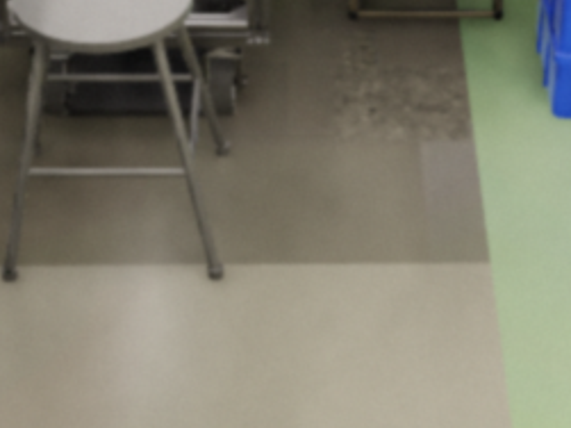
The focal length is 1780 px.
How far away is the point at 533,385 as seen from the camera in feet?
9.60

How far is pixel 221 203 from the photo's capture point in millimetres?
3310

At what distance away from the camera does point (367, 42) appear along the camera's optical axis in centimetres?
372.7

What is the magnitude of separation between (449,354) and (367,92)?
0.78 m

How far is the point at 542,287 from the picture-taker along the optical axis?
3117mm

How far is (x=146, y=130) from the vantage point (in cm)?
348.9

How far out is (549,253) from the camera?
3189 millimetres

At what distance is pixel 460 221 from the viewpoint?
3262 mm

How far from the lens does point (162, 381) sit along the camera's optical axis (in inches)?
116.08

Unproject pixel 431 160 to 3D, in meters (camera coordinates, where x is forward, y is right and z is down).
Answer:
(3.407, 0.280, -0.103)

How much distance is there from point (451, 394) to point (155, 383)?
0.49 metres

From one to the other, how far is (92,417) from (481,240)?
2.613 feet

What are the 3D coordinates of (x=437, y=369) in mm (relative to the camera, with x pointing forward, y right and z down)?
(2960, 255, 261)

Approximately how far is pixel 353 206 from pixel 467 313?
35.3cm

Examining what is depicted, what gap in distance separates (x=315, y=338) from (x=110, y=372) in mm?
348

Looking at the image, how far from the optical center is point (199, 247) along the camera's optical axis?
3.21 m

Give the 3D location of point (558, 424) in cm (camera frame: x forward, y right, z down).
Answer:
(285.8, 44.2, 34.1)
